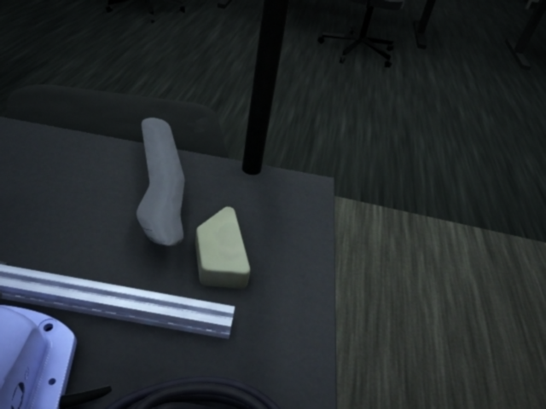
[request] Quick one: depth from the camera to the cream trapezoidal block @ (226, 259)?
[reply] 498 millimeters.
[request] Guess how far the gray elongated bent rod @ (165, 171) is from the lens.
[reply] 561 millimeters.
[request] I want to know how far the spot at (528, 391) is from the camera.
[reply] 1484 millimeters.
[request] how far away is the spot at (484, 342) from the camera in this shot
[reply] 1610 millimeters.
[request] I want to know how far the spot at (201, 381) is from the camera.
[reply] 408 millimeters.
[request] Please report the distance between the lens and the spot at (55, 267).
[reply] 486 millimeters.
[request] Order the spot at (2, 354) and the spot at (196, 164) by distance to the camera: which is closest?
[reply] The spot at (2, 354).
